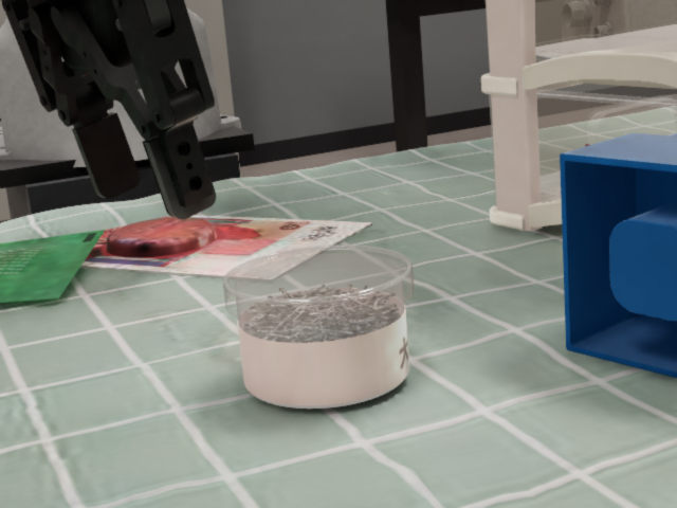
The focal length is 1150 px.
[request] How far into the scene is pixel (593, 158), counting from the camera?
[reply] 34.0 centimetres
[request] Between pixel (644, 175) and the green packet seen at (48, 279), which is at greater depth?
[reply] The green packet seen at (48, 279)
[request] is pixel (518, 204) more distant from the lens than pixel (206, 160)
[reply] Nope
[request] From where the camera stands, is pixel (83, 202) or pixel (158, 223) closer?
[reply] Pixel (158, 223)
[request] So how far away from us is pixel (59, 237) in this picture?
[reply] 54.4 centimetres
